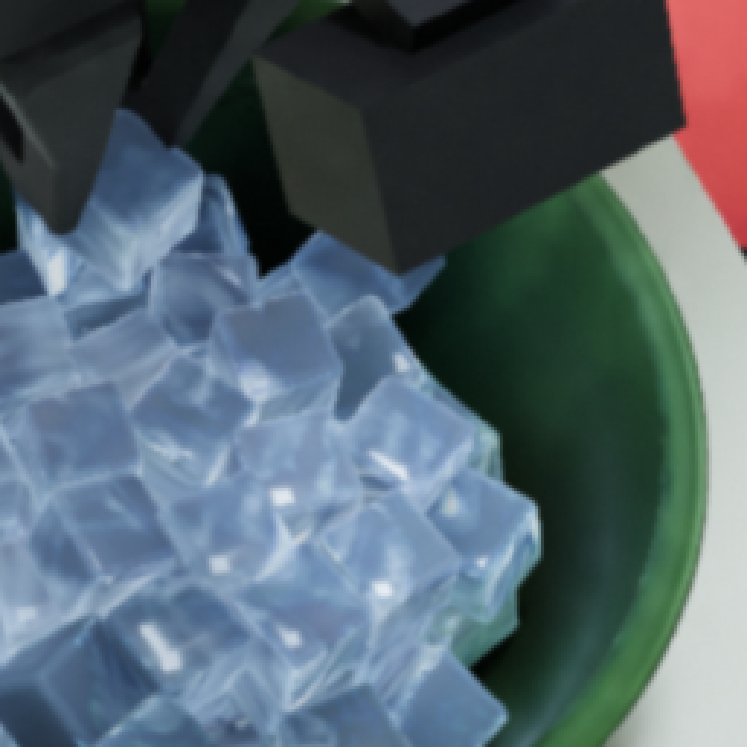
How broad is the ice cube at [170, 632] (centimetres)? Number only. 1.9
